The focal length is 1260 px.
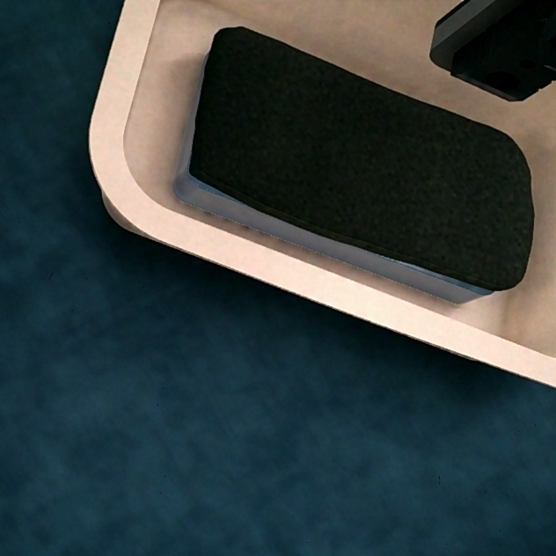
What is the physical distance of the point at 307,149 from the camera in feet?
1.242

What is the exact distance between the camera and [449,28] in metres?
0.244

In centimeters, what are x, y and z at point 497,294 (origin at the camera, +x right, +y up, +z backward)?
(7.3, -0.5, -42.1)

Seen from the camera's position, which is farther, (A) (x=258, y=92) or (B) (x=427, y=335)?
(A) (x=258, y=92)

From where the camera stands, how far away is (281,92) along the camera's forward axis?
380mm

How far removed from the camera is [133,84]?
13.15 inches

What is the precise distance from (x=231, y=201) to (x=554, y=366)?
0.347 ft

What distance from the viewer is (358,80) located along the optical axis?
39.2cm

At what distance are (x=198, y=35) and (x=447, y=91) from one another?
8.6 centimetres

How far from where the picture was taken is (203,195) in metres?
0.371

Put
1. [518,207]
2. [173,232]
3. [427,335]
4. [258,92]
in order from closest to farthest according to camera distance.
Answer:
1. [173,232]
2. [427,335]
3. [258,92]
4. [518,207]

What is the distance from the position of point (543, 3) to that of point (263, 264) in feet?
0.441

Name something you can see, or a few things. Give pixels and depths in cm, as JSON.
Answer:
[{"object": "black eraser", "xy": [385, 151], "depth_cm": 39.0}]

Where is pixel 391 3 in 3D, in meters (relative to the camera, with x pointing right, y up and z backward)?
(0.035, 0.085, -0.391)

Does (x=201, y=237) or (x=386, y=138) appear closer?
(x=201, y=237)

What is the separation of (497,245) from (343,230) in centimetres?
5.2

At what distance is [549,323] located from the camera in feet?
1.306

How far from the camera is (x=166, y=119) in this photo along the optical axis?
1.268ft
